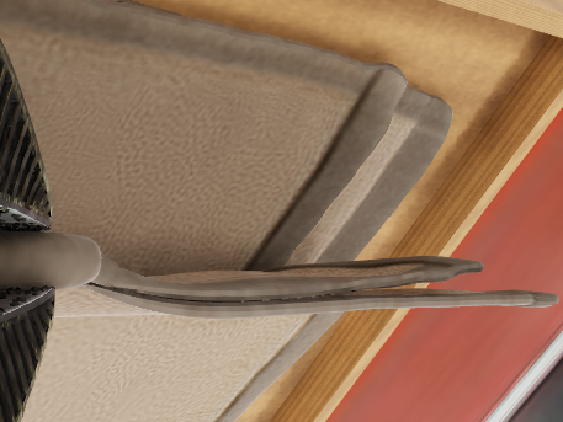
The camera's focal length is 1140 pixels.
**Report the depth value at the spot at (315, 414). [millimetres] Spell it out.**
Four hundred sixty-eight millimetres.

**Is it the spot at (552, 85) or the spot at (123, 95) that's closer to the camera?**
The spot at (123, 95).

**Judging from the image, how far is the spot at (552, 85) from the spot at (361, 67) (millimetres)? Spell it out.**
Ninety-two millimetres.

**Estimate the distance between the camera and the spot at (203, 35). [millimetres] Spell it out.**
Two hundred ninety-four millimetres.

**Give me the direct distance from the spot at (203, 35) to the spot at (171, 96). [millimetres] Spell it out.**
Twenty millimetres.

**Can you measure the spot at (315, 414) to the spot at (123, 95) (millimetres)? Spell it out.**
Two hundred fifteen millimetres.

**What is the distance between the camera and the spot at (171, 96) (millimetres)? Spell it out.**
Three hundred three millimetres.

